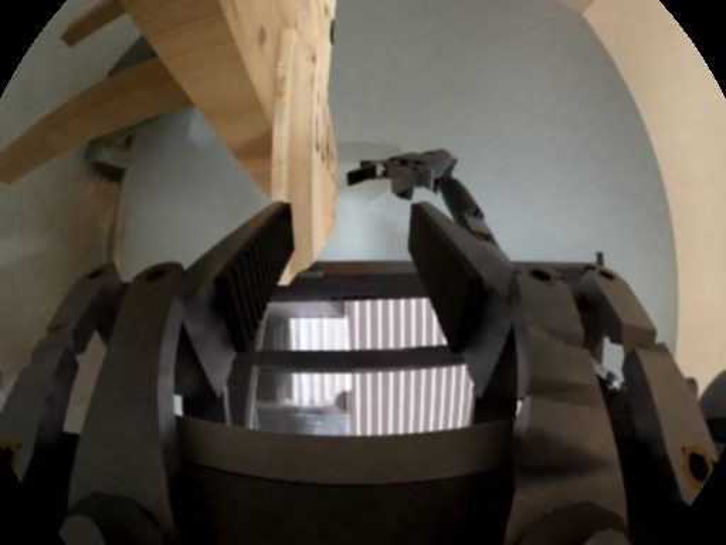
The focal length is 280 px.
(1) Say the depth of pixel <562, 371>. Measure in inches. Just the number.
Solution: 0.9
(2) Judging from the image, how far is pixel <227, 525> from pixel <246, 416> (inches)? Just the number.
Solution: 22.8
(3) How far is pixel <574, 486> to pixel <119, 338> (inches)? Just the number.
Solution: 1.9
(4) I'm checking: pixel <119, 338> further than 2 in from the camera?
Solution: nope
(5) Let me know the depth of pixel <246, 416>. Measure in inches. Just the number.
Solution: 18.6
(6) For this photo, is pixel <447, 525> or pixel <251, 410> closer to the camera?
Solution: pixel <447, 525>
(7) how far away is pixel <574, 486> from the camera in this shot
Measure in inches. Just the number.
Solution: 0.5
